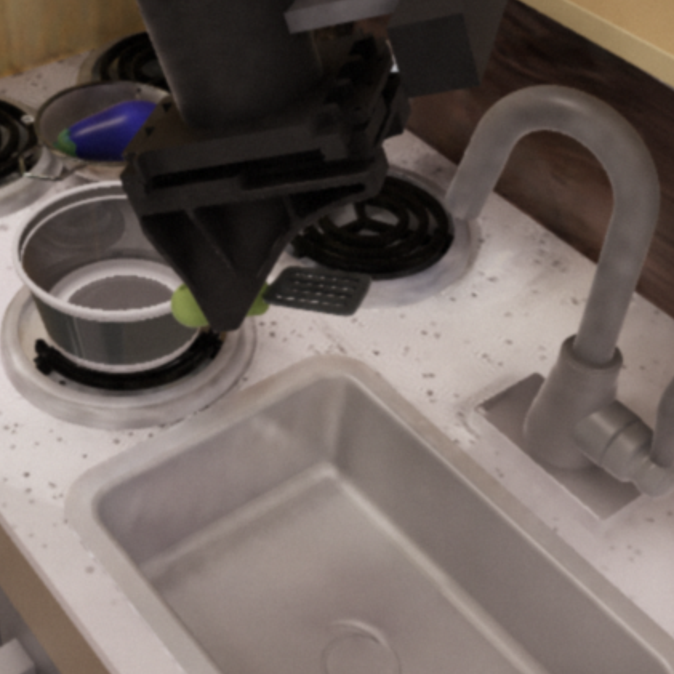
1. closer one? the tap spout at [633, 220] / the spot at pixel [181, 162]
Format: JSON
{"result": "spot at pixel [181, 162]"}
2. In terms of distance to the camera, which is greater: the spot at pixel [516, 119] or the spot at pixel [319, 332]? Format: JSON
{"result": "spot at pixel [319, 332]"}
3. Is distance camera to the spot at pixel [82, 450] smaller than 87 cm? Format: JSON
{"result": true}
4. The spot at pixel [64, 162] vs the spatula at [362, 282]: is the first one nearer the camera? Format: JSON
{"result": false}
